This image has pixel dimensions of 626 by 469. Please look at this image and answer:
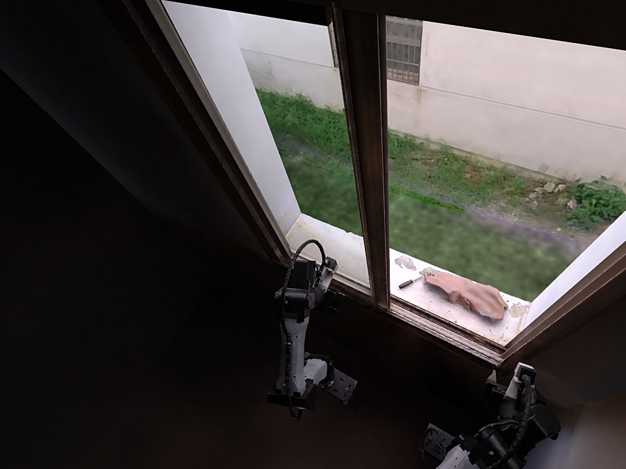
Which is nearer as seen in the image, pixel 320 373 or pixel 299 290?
pixel 299 290

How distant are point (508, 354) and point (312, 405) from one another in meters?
0.629

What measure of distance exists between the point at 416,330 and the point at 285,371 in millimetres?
593

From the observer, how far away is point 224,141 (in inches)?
34.41

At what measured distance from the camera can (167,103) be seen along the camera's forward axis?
2.692 ft

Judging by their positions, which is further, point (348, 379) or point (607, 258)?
point (348, 379)

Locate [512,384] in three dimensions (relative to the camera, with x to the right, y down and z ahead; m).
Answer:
(0.449, 0.338, 0.833)

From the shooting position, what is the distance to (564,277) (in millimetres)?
982

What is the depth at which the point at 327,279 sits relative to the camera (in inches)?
40.38

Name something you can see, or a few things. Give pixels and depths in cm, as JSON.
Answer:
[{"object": "pinkish cloth", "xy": [471, 294], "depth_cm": 128.6}, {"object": "window track", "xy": [479, 351], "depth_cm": 118.9}]

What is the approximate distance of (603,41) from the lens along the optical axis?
1.019 feet

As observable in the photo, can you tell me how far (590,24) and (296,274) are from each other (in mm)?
726

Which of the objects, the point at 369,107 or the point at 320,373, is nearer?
the point at 369,107

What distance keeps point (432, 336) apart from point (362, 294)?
0.893 ft

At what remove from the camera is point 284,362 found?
857 mm

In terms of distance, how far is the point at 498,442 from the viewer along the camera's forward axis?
2.369 ft

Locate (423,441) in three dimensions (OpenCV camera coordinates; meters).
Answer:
(0.329, 0.617, 1.103)

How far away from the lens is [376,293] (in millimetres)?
1221
